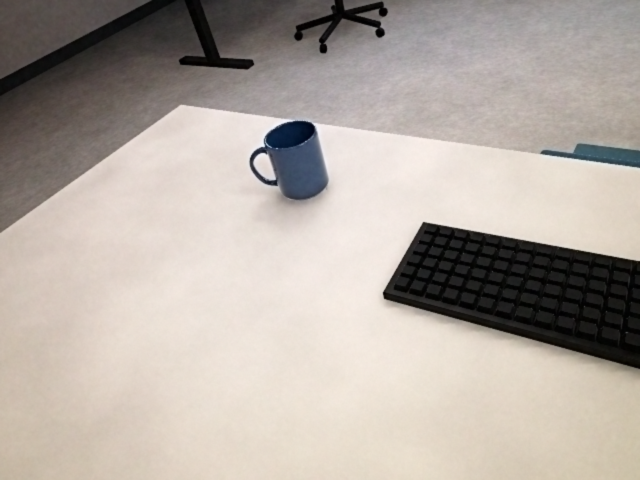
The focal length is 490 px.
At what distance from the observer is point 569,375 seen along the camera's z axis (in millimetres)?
462

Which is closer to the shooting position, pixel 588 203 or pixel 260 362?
pixel 260 362

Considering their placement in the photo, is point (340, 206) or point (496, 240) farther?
point (340, 206)

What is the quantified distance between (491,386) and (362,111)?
2.103 metres

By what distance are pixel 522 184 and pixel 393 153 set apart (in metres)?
0.210

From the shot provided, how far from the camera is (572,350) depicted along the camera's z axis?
1.568 feet

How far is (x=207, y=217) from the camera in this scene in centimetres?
77.7

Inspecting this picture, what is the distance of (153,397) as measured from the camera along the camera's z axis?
545 mm

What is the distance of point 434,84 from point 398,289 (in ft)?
7.009

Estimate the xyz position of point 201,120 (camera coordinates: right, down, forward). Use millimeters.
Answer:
(-250, -252, 1045)

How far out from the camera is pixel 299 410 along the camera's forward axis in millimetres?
495

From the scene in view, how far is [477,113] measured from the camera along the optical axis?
218.8cm

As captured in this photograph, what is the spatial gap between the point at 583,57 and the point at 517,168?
206.2 centimetres

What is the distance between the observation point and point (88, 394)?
56.8 centimetres

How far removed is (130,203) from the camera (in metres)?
0.859

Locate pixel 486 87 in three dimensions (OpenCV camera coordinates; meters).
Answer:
(0.787, -0.721, 2.339)

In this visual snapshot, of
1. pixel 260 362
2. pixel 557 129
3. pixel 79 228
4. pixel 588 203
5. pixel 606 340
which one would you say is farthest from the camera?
pixel 557 129
